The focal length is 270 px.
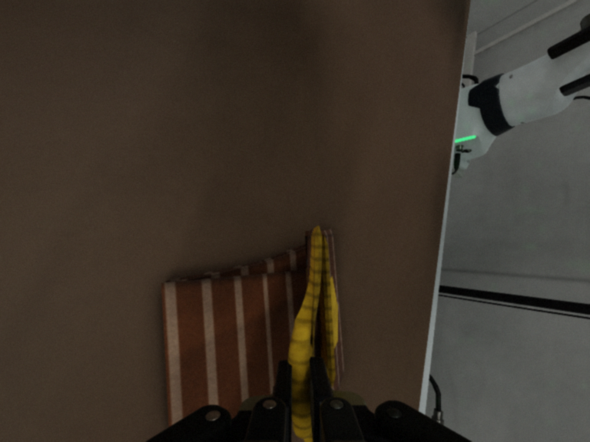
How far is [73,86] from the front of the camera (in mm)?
187

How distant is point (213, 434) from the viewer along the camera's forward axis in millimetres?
82

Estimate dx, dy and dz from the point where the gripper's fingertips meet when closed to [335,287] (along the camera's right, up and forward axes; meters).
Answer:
(0.040, 0.011, 0.146)

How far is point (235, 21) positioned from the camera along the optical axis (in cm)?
26.2

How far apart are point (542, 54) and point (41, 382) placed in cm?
163.7

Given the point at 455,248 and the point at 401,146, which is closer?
the point at 401,146

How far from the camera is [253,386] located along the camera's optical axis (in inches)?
8.86

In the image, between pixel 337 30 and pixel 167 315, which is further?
pixel 337 30

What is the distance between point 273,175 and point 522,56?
1.445m

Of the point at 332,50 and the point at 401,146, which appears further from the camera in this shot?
the point at 401,146

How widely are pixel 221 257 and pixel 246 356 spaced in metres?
0.086

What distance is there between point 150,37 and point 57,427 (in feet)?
0.943

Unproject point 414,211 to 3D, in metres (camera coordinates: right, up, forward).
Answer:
(0.183, 0.015, 0.409)

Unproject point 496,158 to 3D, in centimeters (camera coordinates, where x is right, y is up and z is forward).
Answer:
(79.8, 24.8, 105.4)

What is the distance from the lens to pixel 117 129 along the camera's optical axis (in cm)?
20.0

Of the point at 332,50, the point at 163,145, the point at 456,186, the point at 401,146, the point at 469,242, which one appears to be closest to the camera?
the point at 163,145

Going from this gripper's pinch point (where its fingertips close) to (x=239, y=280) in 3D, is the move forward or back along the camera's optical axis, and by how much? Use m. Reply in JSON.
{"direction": "forward", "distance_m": 0.088}

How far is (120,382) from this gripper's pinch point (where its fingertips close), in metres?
0.142

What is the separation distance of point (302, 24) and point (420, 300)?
0.403 m

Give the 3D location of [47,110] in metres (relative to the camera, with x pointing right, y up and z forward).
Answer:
(-0.166, 0.074, 0.179)

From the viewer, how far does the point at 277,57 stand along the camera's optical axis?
11.29 inches

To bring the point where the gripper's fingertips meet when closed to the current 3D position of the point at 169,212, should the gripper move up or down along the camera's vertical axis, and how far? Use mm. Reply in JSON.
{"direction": "up", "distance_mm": 88}

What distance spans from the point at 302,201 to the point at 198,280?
0.445ft

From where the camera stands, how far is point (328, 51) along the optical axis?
0.330 m

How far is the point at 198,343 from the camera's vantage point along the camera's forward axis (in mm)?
205

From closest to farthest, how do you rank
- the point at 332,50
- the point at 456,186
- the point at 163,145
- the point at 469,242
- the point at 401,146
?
the point at 163,145, the point at 332,50, the point at 401,146, the point at 469,242, the point at 456,186

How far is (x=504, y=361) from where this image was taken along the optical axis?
817mm
